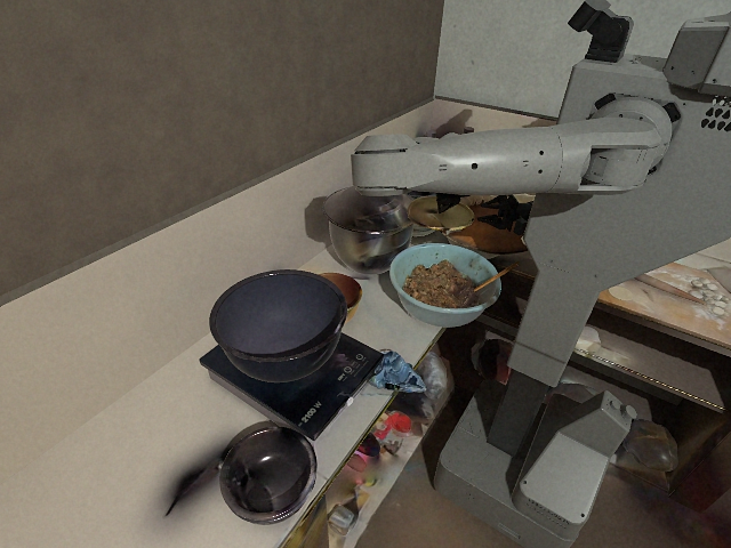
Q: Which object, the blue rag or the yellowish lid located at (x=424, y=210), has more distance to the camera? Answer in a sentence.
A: In this photo, of the blue rag and the yellowish lid located at (x=424, y=210), the more distant one is the yellowish lid.
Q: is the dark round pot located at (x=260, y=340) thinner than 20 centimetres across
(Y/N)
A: N.
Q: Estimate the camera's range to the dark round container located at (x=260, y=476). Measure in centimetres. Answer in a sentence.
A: The estimated depth of the dark round container located at (x=260, y=476) from the camera is 92.9 centimetres.
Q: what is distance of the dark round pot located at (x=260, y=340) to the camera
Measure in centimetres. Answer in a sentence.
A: The photo places the dark round pot located at (x=260, y=340) at a depth of 113.9 centimetres.
